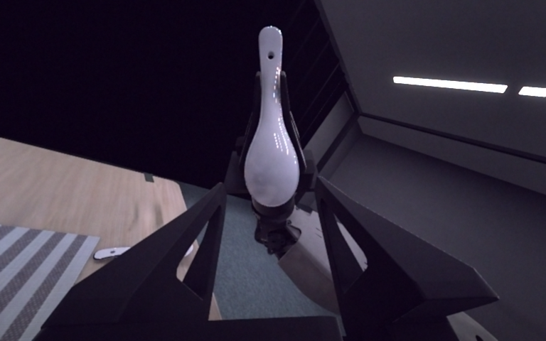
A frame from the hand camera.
Along the direction of approach, how far does the white ceramic spoon at (270, 171) lie ahead of the tips, in mm?
Answer: 5 millimetres
I want to know how far the surface at (289, 235) is from the camera. Measure in mm.
Answer: 254 millimetres
how much do we shift the wrist sideways to center the fingers on the surface at (286, 123)
Measure in mm.
Answer: right 14 millimetres
My fingers vs the surface at (289, 235): how far apart, left to right, in mm?
Answer: right 29 millimetres
Is the surface at (281, 47) left or right of the gripper, and by how much, in mm?
Answer: right 10 millimetres
What's the remaining forward stroke to the surface at (286, 123), in mm?
Answer: 41 millimetres
The surface at (281, 47): still ahead of the fingertips after they advance 30 millimetres in the direction they face? Yes or no?
Answer: yes
